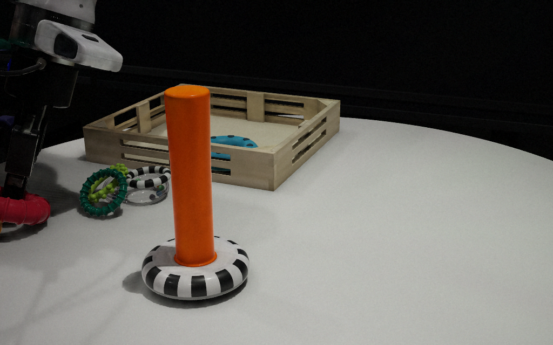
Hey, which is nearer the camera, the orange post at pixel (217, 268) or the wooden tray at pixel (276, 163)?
The orange post.

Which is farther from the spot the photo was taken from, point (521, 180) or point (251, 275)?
Point (521, 180).

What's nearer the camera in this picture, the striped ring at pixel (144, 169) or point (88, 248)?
Point (88, 248).

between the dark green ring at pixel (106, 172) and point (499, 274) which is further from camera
The dark green ring at pixel (106, 172).

